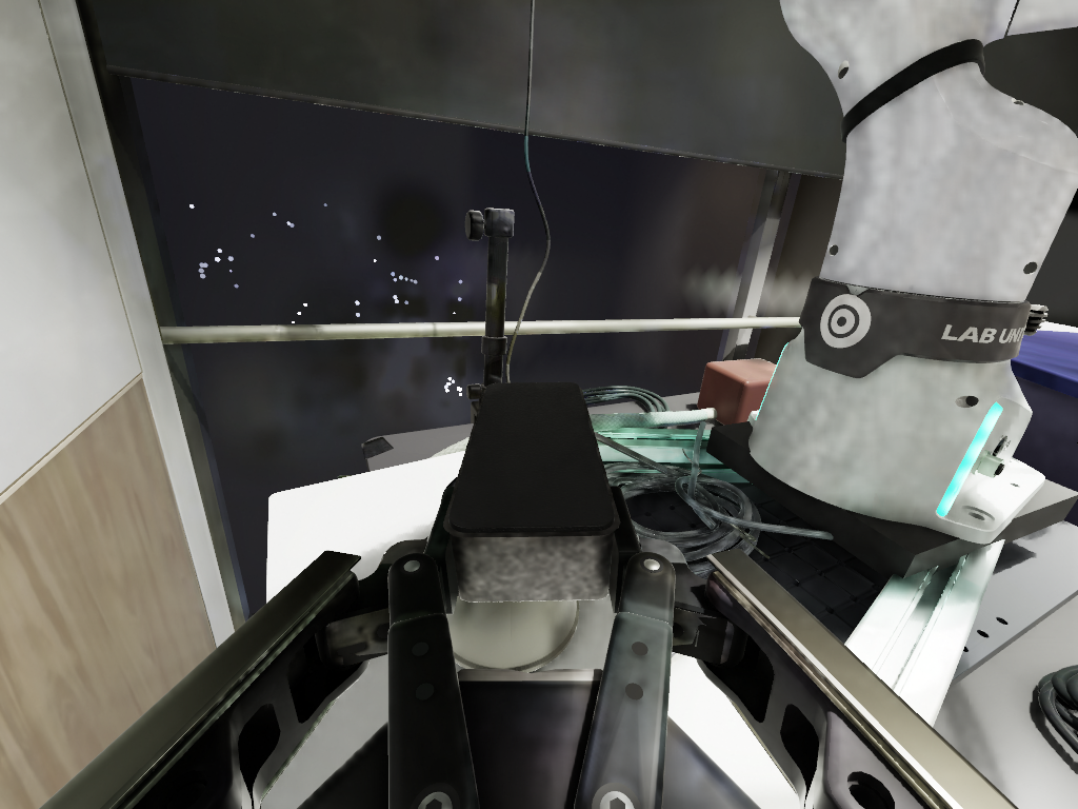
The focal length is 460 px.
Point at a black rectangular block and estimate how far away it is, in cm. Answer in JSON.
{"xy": [539, 454], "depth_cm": 17.0}
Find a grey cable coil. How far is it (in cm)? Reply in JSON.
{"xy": [702, 541], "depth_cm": 32.2}
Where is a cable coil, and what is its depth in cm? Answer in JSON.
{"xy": [591, 396], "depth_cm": 62.1}
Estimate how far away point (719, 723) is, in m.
0.181
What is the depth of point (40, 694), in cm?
47.8
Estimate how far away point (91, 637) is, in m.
0.571
